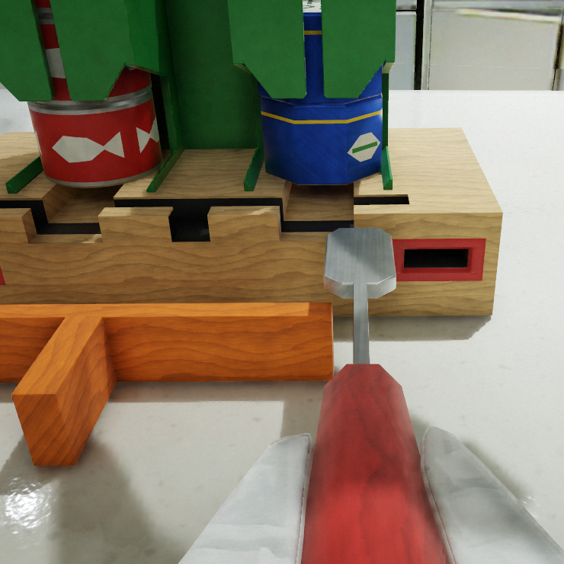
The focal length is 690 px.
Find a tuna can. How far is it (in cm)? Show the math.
Location: (79, 160)
Edges: (38, 147), (158, 135)
Apparent span = √((158 - 38)² + (147 - 135)²) = 121 px
True span ≈ 5.2 cm
Distance from the camera = focal length × true span / apparent span = 690 × 5.2 / 121 = 29.7 cm
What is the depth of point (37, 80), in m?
0.277
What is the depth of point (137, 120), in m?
0.304
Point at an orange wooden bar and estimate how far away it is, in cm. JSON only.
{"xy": [34, 351], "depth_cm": 25.6}
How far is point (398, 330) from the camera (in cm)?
29.5
